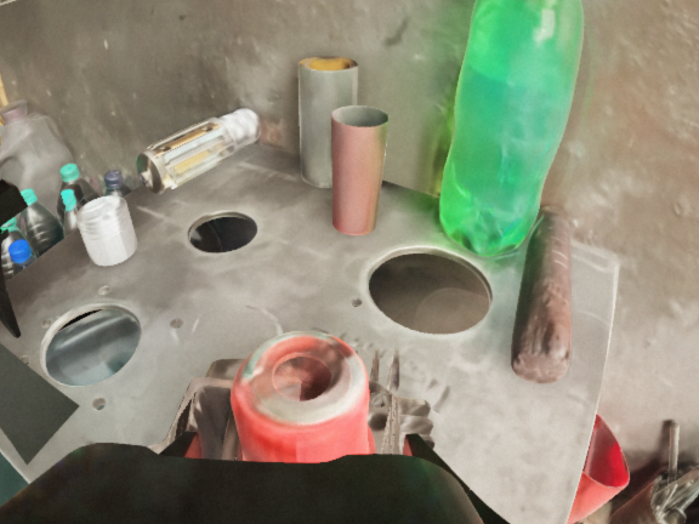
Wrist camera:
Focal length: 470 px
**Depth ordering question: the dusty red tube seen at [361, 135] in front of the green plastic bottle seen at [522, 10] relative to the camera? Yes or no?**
no

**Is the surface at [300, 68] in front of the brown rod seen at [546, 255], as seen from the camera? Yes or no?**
no

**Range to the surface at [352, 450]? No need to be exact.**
I'd estimate 12 cm.

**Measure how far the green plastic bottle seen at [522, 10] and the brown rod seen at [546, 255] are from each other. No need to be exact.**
Just about 18 cm.

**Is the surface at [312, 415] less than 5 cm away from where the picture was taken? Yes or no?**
no

